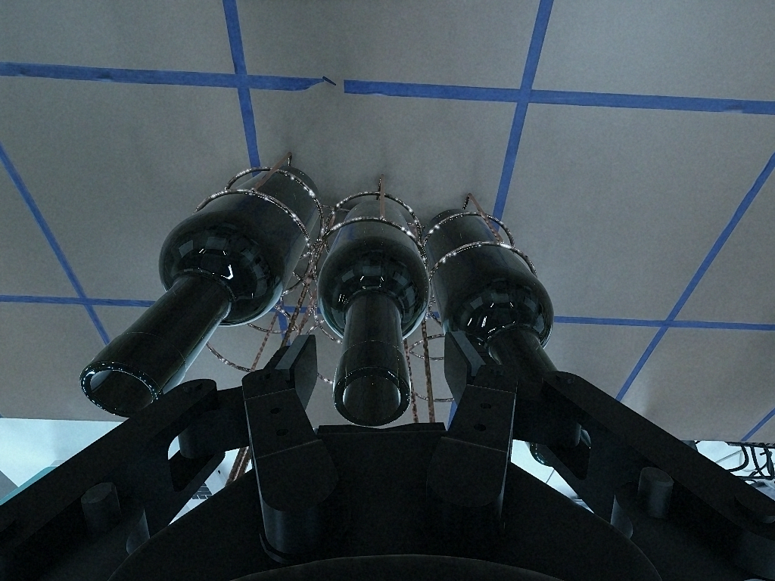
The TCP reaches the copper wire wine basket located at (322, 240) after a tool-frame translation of 4.1cm to the left, 4.1cm up and 10.8cm forward.
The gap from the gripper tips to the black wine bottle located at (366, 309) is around 2.6cm.
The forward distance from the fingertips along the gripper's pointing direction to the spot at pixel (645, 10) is 15.8cm.
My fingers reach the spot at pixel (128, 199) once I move 25.2cm to the left, 7.4cm up and 22.7cm forward.
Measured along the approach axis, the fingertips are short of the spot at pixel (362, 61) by 17.7cm.
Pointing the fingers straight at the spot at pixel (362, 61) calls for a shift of 1.3cm to the left and 18.1cm up.
